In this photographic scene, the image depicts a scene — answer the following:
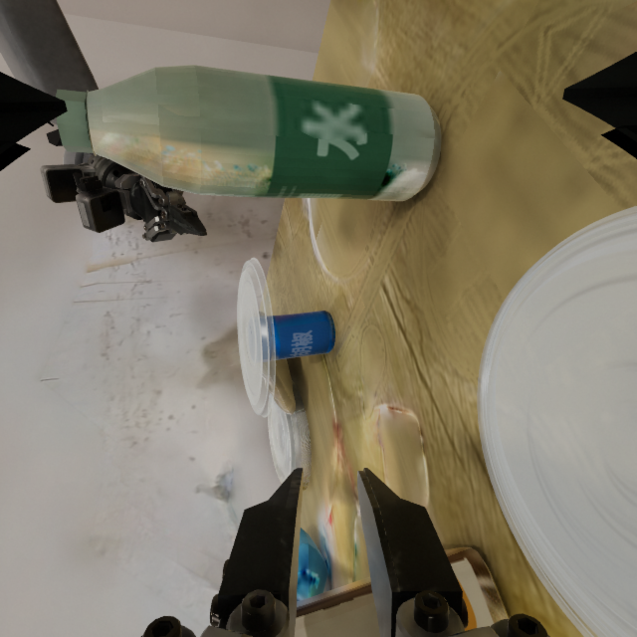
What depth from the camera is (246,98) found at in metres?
0.18

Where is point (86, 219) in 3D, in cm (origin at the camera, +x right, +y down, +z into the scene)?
(-26.1, -11.1, 46.6)

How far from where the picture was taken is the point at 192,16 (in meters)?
1.39

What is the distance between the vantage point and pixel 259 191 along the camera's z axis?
0.21 meters

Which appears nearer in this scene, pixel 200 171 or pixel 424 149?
pixel 200 171

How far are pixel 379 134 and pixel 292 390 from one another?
34.6 centimetres

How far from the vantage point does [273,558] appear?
0.264 ft

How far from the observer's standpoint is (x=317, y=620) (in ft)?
0.57

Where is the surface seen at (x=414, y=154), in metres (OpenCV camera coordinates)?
(0.050, -0.084, 0.214)

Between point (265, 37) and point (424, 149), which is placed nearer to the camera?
point (424, 149)

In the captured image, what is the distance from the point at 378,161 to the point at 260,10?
1736 millimetres

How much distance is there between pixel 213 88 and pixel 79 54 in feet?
1.57

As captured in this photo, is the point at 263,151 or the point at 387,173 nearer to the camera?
the point at 263,151

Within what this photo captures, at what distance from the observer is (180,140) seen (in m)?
0.18

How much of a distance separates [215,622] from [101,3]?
67.61 inches

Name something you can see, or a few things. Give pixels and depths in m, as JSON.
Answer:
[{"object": "blue shaker", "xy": [288, 341], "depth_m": 0.370}, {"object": "green water bottle", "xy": [369, 159], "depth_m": 0.209}]

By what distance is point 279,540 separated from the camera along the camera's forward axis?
8.6 cm

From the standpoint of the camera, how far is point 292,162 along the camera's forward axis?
0.648 ft
